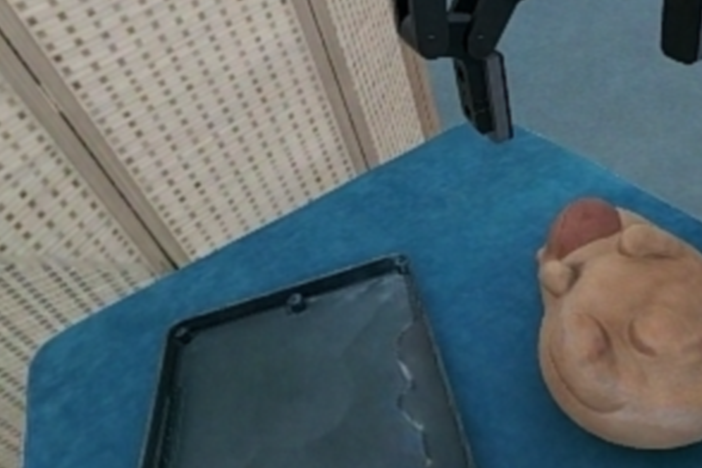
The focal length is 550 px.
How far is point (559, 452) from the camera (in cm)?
41.9
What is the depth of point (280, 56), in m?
1.071
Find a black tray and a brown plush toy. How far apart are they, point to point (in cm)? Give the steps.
Black tray: at (356, 347), depth ≈ 54.4 cm
Brown plush toy: at (607, 361), depth ≈ 33.2 cm
Difference in the image plane ≈ 17.2 cm
Depth difference = 54.4 - 33.2 = 21.2 cm
Total distance = sqrt(difference in the image plane^2 + depth difference^2) = sqrt(17.2^2 + 21.2^2) = 27.3 cm
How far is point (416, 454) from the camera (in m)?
0.445
